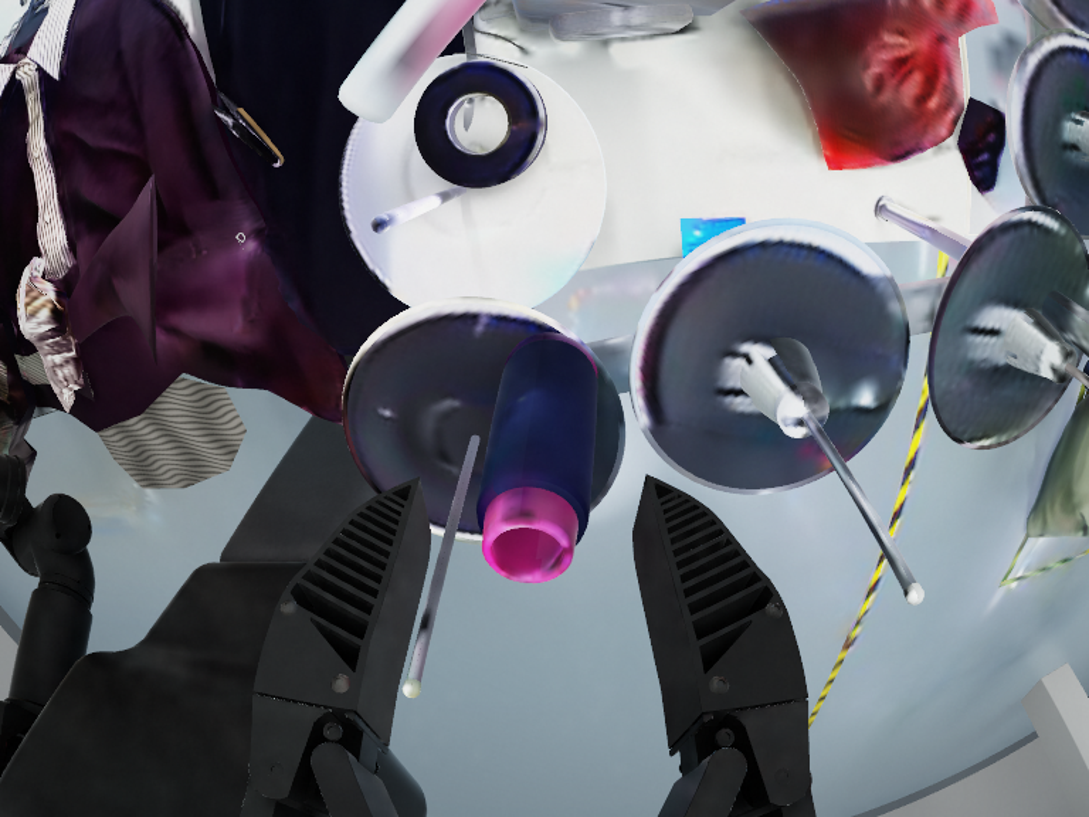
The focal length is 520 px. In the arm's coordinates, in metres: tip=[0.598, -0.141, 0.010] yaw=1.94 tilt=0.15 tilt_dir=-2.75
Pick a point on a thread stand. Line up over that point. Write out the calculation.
Thread stand: pixel (745, 395)
Spot straight below the gripper: (536, 365)
Gap right in the picture: about 0.089 m
Gap up in the picture: about -0.010 m
Picture right, in the arm's axes = (cos(yaw), sin(yaw)) = (cos(1.94), sin(1.94)) = (-0.361, 0.933)
Picture up, in the arm's axes = (-sin(yaw), cos(yaw)) = (-0.933, -0.361)
Move = gap right * picture right + gap up * picture up = 0.089 * (-0.361, 0.933) + (-0.010) * (-0.933, -0.361) = (-0.023, 0.087) m
New position = tip + move = (0.598, -0.141) + (-0.023, 0.087) = (0.575, -0.054) m
Length of the move = sqrt((-0.023)^2 + 0.087^2) = 0.090 m
Lined up to begin with (within 0.02 m)? 0.090 >= 0.02, so no
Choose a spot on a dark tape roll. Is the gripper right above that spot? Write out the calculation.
Dark tape roll: pixel (519, 143)
Spot straight below the gripper: (536, 365)
Gap right in the picture: about -0.013 m
Gap up in the picture: about 0.086 m
Picture right, in the arm's axes = (cos(yaw), sin(yaw)) = (cos(1.94), sin(1.94)) = (-0.361, 0.933)
Picture up, in the arm's axes = (-sin(yaw), cos(yaw)) = (-0.933, -0.361)
Move = gap right * picture right + gap up * picture up = -0.013 * (-0.361, 0.933) + 0.086 * (-0.933, -0.361) = (-0.076, -0.043) m
New position = tip + move = (0.598, -0.141) + (-0.076, -0.043) = (0.522, -0.184) m
Length of the move = sqrt((-0.076)^2 + (-0.043)^2) = 0.087 m
Lined up (within 0.02 m)? 0.087 >= 0.02, so no
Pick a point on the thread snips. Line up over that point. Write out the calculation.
Thread snips: pixel (254, 128)
Spot straight below the gripper: (536, 365)
Gap right in the picture: about -0.259 m
Gap up in the picture: about 0.125 m
Picture right, in the arm's axes = (cos(yaw), sin(yaw)) = (cos(1.94), sin(1.94)) = (-0.361, 0.933)
Picture up, in the arm's axes = (-sin(yaw), cos(yaw)) = (-0.933, -0.361)
Move = gap right * picture right + gap up * picture up = -0.259 * (-0.361, 0.933) + 0.125 * (-0.933, -0.361) = (-0.023, -0.287) m
New position = tip + move = (0.598, -0.141) + (-0.023, -0.287) = (0.575, -0.428) m
Length of the move = sqrt((-0.023)^2 + (-0.287)^2) = 0.288 m
Lined up to begin with (within 0.02 m)? 0.288 >= 0.02, so no
